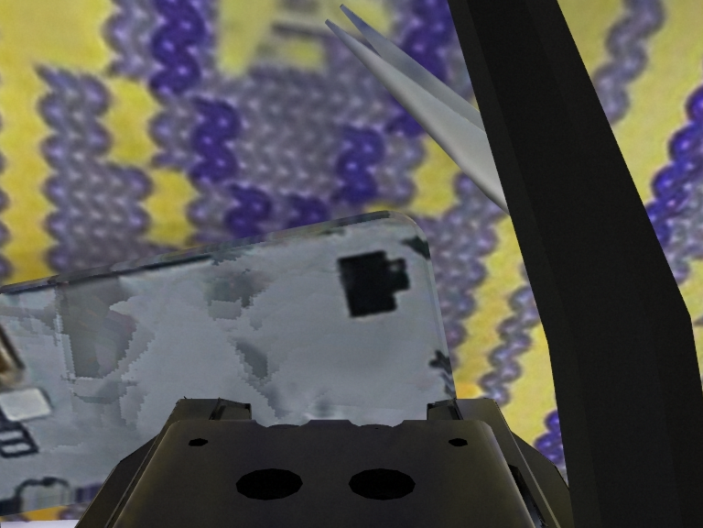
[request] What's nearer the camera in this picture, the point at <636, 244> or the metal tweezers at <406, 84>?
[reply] the point at <636, 244>
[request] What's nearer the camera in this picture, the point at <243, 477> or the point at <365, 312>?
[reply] the point at <243, 477>
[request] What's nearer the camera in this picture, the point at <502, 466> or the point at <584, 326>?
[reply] the point at <584, 326>
